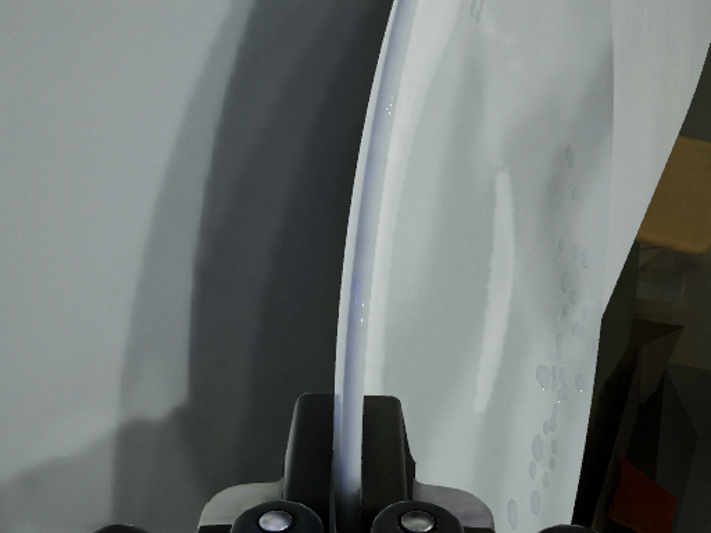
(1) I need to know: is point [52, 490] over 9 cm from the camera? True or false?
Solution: True.
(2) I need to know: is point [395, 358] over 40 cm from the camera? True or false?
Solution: False.
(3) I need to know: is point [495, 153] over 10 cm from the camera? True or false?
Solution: True.
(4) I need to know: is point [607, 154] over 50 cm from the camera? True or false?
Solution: False.
